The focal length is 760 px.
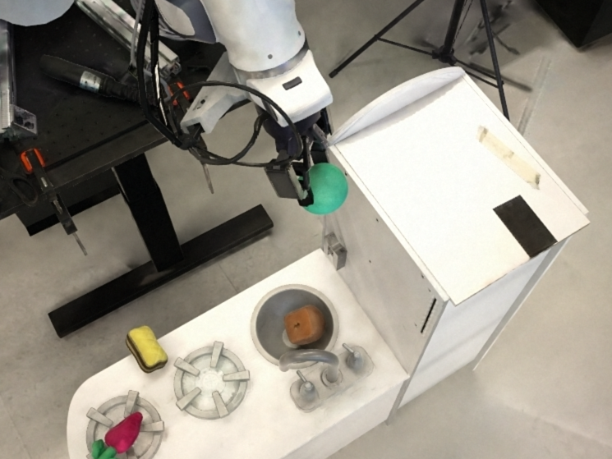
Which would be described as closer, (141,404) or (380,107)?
(380,107)

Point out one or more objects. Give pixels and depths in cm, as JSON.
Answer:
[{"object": "yellow striped plush toy", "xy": [151, 362], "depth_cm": 132.5}, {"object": "pink radish plush", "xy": [126, 428], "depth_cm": 125.3}, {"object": "green plush toy", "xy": [334, 195], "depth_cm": 95.7}, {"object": "brown plush toy", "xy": [297, 329], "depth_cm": 140.6}, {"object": "scissors", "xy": [6, 175], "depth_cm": 124.1}]

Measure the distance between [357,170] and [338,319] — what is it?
0.393 metres

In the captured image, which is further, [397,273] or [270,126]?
[397,273]

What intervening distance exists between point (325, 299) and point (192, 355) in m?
0.267

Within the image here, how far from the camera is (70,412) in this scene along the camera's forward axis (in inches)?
52.50

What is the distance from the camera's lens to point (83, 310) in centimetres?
185.4

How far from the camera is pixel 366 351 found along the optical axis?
4.536ft

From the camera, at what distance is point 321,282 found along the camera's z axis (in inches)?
56.82

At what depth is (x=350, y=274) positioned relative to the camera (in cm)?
138.1

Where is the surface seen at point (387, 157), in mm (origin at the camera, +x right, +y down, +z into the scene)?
(121, -107, 1121)

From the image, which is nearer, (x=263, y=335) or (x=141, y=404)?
(x=141, y=404)

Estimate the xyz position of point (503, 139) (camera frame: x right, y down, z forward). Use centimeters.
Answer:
(29.7, -13.4, 113.3)

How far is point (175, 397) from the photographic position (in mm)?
1346

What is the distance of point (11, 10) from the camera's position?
1.287 metres

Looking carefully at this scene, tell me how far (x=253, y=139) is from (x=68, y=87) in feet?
2.062

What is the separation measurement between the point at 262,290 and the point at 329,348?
0.171 meters

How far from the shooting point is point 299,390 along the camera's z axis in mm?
1335
